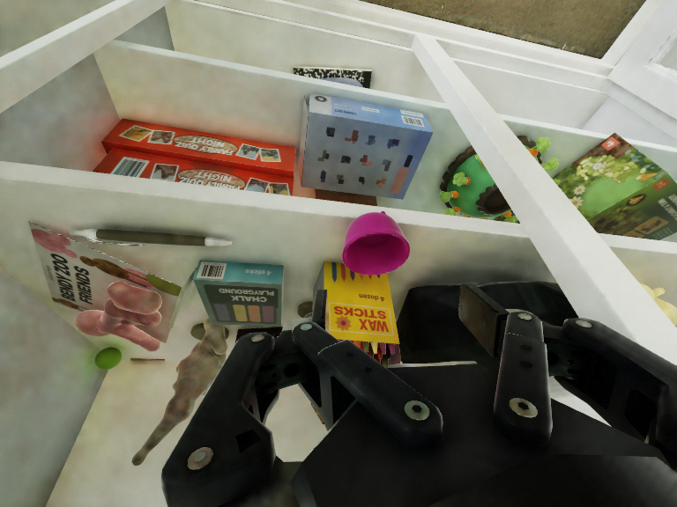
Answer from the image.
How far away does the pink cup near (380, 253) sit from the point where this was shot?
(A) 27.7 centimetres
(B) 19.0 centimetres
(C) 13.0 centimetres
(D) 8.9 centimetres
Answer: (A) 27.7 centimetres
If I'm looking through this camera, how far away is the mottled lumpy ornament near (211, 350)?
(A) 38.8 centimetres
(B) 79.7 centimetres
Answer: (A) 38.8 centimetres
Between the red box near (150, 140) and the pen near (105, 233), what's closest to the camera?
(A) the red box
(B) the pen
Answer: (B) the pen
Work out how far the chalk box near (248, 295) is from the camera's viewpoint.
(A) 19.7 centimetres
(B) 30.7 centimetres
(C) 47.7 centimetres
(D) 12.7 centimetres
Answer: (B) 30.7 centimetres
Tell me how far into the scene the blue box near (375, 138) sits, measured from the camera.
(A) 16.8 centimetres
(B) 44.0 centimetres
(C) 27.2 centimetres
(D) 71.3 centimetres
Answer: (B) 44.0 centimetres
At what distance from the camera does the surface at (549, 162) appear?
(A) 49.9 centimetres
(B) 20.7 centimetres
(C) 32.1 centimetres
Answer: (A) 49.9 centimetres
